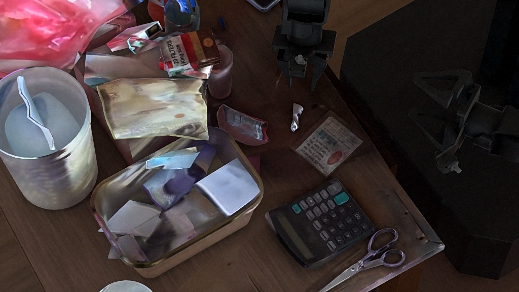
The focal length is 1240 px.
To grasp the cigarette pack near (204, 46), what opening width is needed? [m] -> 0.06 metres
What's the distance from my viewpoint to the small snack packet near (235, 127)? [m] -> 2.10 metres
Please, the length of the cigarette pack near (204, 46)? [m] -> 0.09 metres
